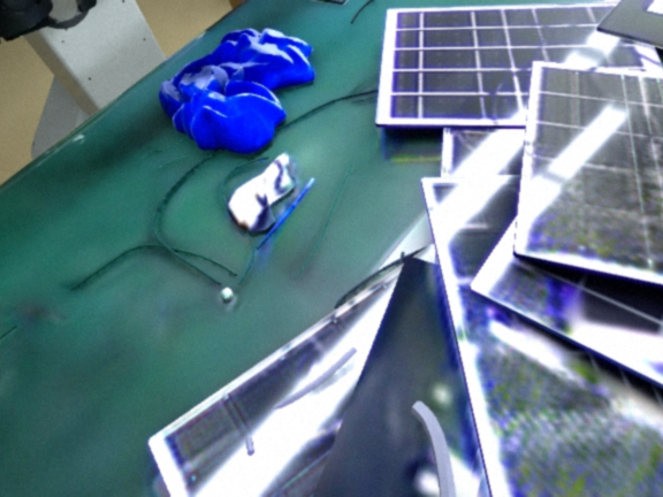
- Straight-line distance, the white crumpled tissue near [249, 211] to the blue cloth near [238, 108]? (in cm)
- 11cm
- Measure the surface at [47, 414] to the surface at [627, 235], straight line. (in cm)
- 40cm
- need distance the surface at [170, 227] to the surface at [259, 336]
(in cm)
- 14cm
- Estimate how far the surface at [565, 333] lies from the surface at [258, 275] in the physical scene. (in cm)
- 21cm
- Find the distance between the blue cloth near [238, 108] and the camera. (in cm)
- 40cm
